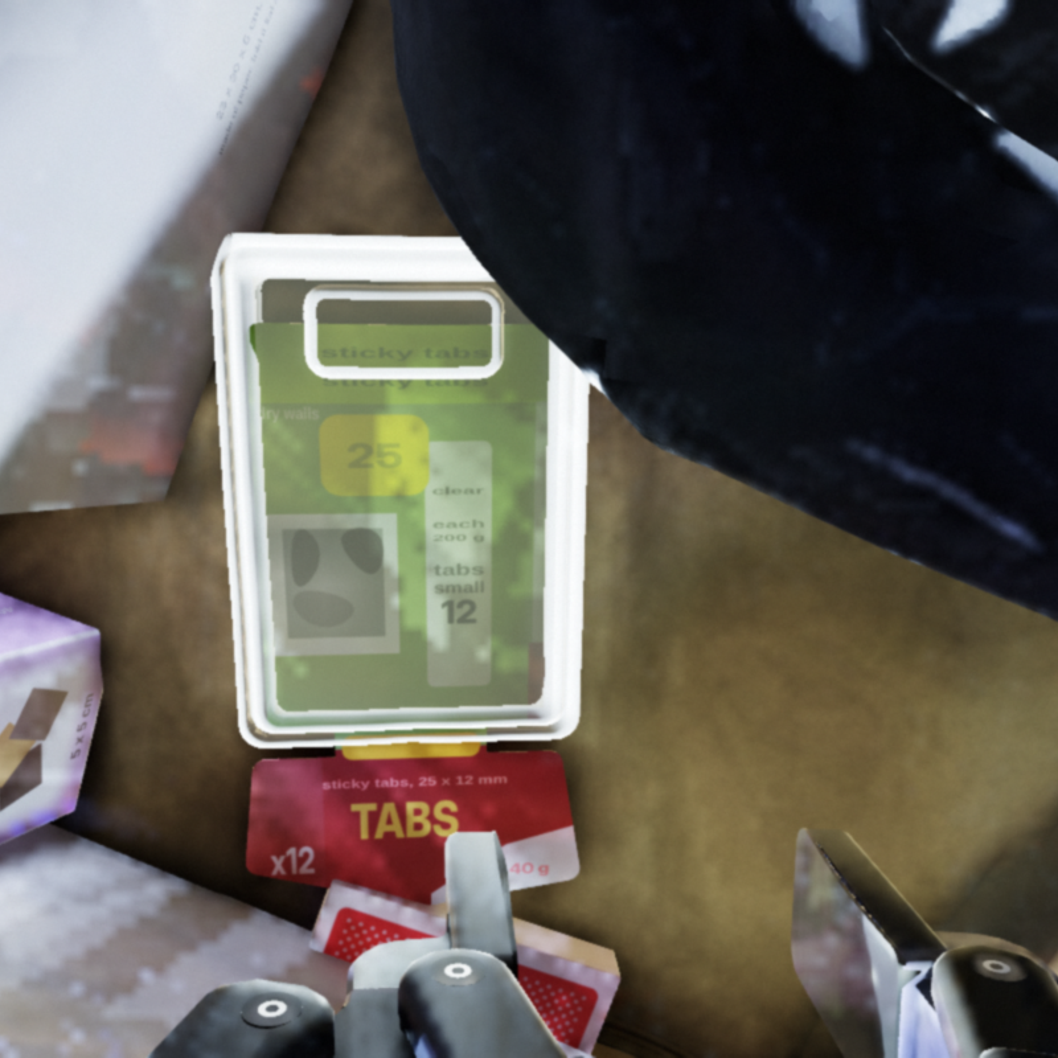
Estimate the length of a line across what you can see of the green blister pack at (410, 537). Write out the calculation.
Actual span ≈ 19.4 cm
Opposite edges: (394, 236), (430, 904)
Apparent span = √((430 − 394)² + (904 − 236)²) = 669 px
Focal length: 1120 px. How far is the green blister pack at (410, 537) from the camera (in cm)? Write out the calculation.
Depth = focal length × actual span ÷ apparent span = 1120 × 19.4 ÷ 669 = 32.5 cm
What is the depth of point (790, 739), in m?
0.326
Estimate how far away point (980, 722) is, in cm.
29.9
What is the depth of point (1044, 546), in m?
0.210
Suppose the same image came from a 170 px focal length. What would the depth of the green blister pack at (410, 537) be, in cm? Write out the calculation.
Depth = focal length × actual span ÷ apparent span = 170 × 19.4 ÷ 669 = 4.9 cm
